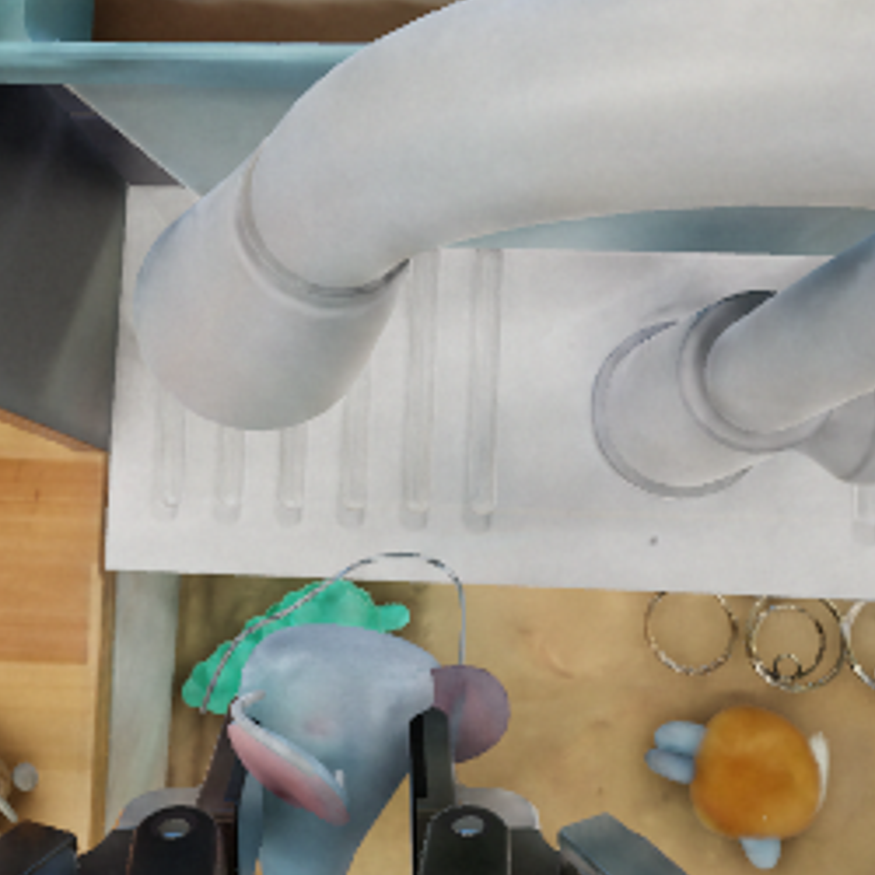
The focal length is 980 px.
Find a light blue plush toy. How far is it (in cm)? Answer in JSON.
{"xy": [320, 750], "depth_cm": 16.6}
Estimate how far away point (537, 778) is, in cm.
36.6
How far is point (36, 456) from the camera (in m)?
0.287
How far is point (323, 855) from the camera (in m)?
0.174
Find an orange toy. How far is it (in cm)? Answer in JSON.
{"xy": [771, 778], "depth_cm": 33.4}
